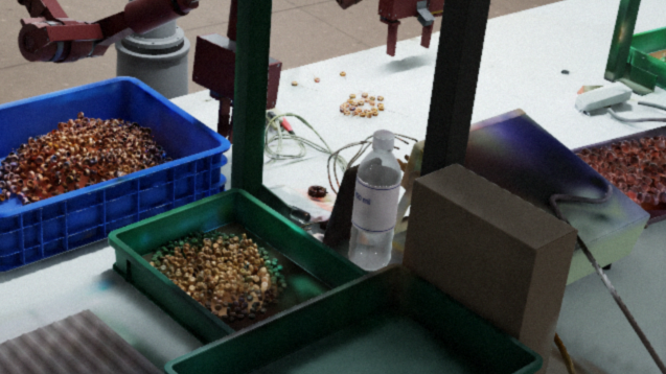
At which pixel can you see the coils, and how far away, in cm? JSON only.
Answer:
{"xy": [222, 291], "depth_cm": 161.0}

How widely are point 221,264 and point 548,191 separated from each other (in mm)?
504

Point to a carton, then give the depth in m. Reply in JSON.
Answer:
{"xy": [520, 272], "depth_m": 1.275}

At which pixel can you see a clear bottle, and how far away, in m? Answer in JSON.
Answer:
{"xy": [377, 242], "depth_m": 1.696}

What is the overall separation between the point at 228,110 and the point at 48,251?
1.432 feet

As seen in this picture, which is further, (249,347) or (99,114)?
(99,114)

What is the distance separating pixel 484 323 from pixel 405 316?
0.422 ft

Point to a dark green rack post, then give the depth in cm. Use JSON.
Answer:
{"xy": [249, 173], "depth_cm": 182.7}

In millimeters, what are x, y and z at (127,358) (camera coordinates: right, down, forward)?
(-267, 223, 1467)

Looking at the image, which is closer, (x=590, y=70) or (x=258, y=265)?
(x=258, y=265)

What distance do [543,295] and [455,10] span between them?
34.9 cm

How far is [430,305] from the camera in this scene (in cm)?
139.3

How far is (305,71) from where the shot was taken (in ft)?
7.732

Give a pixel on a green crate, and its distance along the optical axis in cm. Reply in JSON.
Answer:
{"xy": [288, 232], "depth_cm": 171.8}

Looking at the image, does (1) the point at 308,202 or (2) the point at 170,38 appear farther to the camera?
(2) the point at 170,38

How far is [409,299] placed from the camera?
1.419m

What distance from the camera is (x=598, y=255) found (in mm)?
1687

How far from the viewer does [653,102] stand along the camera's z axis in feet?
7.766

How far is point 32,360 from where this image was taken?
56.93 inches

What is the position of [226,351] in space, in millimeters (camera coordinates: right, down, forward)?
(-119, 184, 1265)

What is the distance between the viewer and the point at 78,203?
169.0 cm

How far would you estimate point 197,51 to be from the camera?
1946mm
